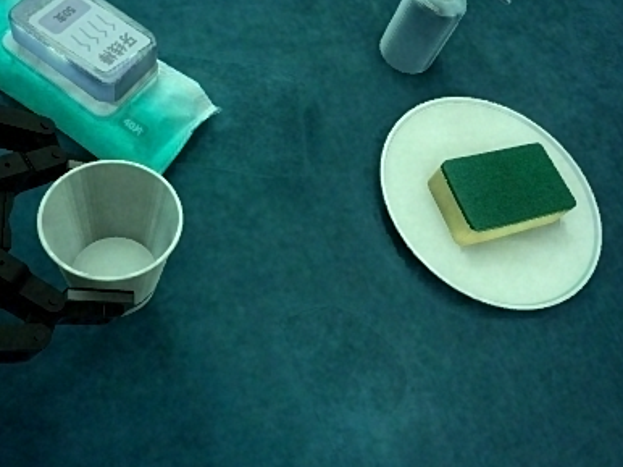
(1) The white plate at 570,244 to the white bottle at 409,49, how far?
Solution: 22.1 centimeters.
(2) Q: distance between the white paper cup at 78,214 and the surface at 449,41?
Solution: 42.4 centimeters.
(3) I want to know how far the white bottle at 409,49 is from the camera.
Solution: 54.5 centimeters.
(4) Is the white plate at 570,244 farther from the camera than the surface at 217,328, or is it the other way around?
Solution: The white plate at 570,244.
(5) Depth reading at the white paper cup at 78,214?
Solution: 35.1 centimeters.
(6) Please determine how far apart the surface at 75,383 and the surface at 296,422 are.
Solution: 14.4 centimeters.
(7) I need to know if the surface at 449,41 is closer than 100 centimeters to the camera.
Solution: Yes.
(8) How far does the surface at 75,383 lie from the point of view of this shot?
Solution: 38.2 centimeters.
